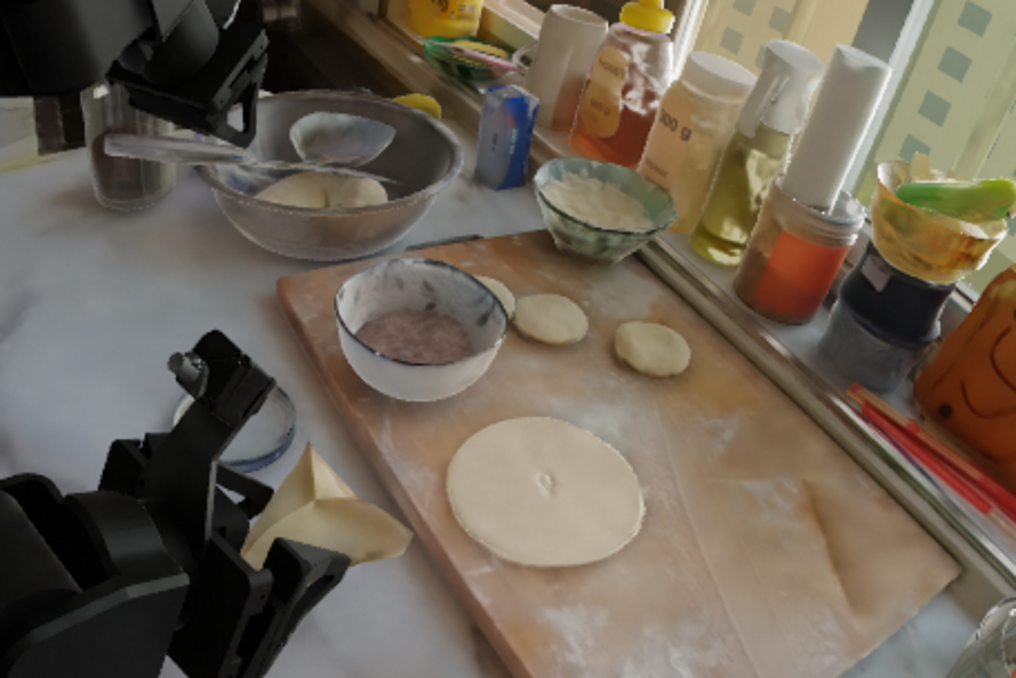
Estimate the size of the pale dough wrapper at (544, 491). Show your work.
Physical size ~ 12.4 cm
Edges: (447, 491), (641, 491)
Size in pixels = 641 - 447 = 194 px
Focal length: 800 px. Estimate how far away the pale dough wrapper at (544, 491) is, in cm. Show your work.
Distance = focal length * physical size / size in pixels = 800 * 12.4 / 194 = 51.1 cm
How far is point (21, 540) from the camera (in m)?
0.218
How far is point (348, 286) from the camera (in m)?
0.517
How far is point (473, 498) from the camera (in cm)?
47.4
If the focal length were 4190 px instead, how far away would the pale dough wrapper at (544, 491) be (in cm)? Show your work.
Distance = focal length * physical size / size in pixels = 4190 * 12.4 / 194 = 267.8 cm
